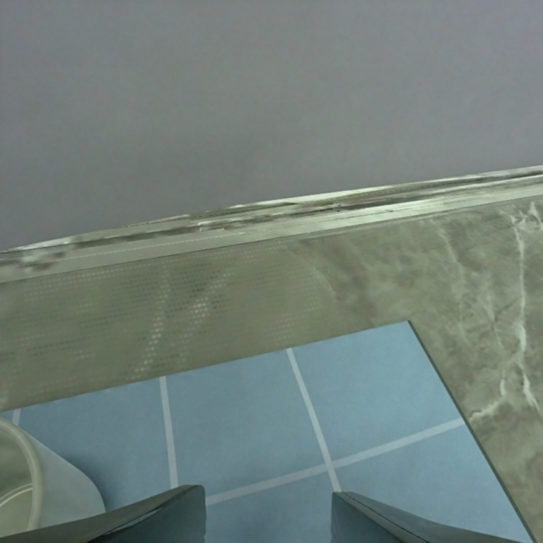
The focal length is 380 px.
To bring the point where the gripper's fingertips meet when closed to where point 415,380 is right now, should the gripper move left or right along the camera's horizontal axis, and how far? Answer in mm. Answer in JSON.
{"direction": "right", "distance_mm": 92}

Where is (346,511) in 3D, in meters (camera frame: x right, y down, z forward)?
(0.013, 0.041, 0.066)

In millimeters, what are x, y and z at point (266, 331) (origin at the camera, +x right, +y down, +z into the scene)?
(-4, 40, 257)

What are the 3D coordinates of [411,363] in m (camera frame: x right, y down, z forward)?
(0.090, 0.059, 0.247)

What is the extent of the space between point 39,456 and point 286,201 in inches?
10.68

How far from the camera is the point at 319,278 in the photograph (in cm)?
28.7

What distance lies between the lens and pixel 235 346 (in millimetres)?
249

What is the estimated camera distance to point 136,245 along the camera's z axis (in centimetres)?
30.4

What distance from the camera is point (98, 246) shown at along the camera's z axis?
301 millimetres

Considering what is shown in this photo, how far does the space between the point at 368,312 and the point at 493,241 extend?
0.14m

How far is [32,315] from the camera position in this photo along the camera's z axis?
25.3 centimetres

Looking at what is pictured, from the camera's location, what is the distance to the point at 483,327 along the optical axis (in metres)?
0.27

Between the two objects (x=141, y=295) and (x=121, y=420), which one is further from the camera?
(x=141, y=295)

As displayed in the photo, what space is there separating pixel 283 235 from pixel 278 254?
2.9 centimetres

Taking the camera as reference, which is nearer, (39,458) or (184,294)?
(39,458)

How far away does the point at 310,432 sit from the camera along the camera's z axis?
0.711ft

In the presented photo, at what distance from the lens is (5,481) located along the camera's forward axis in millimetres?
181

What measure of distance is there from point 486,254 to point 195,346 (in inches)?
9.50

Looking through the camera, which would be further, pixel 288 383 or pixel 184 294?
pixel 184 294

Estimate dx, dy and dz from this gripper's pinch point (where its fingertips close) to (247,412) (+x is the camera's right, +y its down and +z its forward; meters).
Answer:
(-0.011, 0.038, 0.141)

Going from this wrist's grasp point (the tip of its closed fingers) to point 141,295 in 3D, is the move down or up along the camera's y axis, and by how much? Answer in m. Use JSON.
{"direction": "up", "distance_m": 0.027}

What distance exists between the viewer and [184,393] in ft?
0.74

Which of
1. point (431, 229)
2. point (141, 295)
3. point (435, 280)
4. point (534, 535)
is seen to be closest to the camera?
point (534, 535)

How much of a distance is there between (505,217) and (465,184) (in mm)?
57

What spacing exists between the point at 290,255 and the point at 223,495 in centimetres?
16.8

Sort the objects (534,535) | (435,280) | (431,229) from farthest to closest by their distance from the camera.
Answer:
(431,229), (435,280), (534,535)

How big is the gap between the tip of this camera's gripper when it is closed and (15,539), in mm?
51
